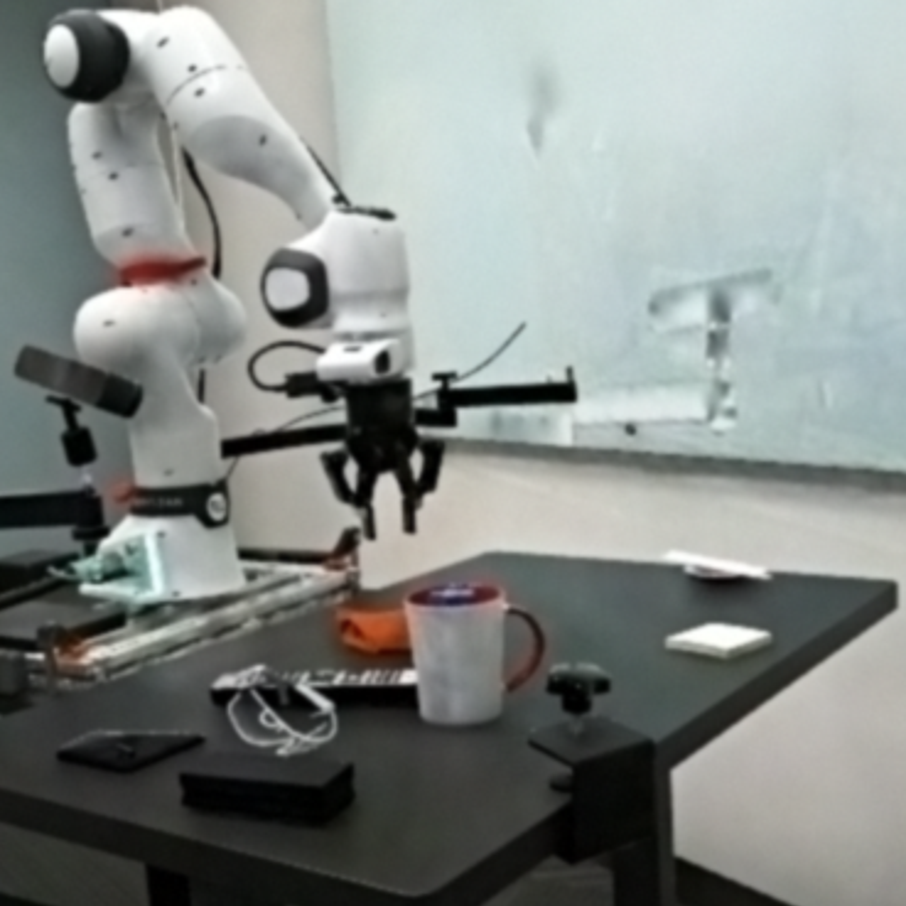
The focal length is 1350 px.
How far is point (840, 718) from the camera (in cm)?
223.1
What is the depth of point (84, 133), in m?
1.654
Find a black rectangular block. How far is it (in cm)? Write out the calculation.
Position in the image: (229, 774)
Edges: (179, 778), (355, 793)
Size in pixels = sqrt((355 - 179)**2 + (793 - 778)**2) = 177 px
Physical size ~ 13.6 cm
Distance = focal length * physical size / size in pixels = 1350 * 13.6 / 177 = 103.7 cm
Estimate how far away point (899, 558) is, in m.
2.085
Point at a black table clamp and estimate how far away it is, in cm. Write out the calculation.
Position in the image: (600, 784)
Edges: (570, 662), (617, 849)
Size in pixels = sqrt((617 - 570)**2 + (849 - 662)**2) = 193 px
Physical size ~ 14.3 cm
Distance = focal length * physical size / size in pixels = 1350 * 14.3 / 193 = 100.0 cm
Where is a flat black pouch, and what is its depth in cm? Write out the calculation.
Position in the image: (126, 747)
Edges: (57, 752), (181, 752)
Size in pixels = 181 - 57 = 124 px
Physical size ~ 10.8 cm
Distance = focal length * physical size / size in pixels = 1350 * 10.8 / 124 = 117.6 cm
